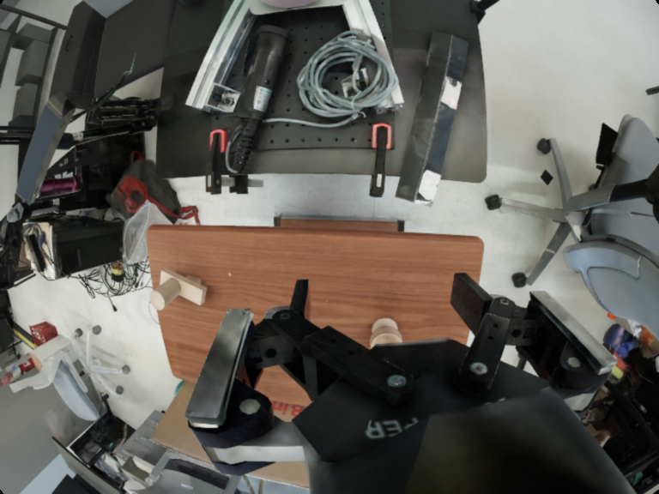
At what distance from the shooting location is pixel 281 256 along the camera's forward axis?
0.433 metres

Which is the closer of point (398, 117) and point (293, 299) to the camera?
point (293, 299)

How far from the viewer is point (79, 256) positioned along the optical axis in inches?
38.05

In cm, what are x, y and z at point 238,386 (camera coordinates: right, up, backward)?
(-2.7, -4.1, -7.4)

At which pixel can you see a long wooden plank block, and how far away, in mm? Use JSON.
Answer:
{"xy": [191, 286], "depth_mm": 417}

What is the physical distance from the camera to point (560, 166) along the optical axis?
0.862m

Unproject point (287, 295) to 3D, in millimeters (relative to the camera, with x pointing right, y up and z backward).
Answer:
(-67, -78, -445)

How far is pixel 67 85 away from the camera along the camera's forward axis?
0.853 meters

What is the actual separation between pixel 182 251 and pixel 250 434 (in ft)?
1.520

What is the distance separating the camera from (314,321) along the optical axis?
44.8 centimetres

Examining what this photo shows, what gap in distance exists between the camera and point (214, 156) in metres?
0.407

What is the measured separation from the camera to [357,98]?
34.0cm

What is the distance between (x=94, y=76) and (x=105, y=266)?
1.164m

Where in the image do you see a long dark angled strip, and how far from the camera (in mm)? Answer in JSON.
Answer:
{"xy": [443, 96], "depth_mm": 363}

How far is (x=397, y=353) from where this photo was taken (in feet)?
0.301

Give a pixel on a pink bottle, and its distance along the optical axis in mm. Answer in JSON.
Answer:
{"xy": [69, 187], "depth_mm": 745}

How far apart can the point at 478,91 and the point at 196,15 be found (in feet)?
1.825

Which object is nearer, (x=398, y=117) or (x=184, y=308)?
(x=398, y=117)

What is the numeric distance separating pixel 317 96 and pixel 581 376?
42.0 cm

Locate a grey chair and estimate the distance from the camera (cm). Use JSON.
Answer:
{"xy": [619, 270], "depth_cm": 40.8}

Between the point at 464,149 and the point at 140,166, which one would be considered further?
the point at 140,166
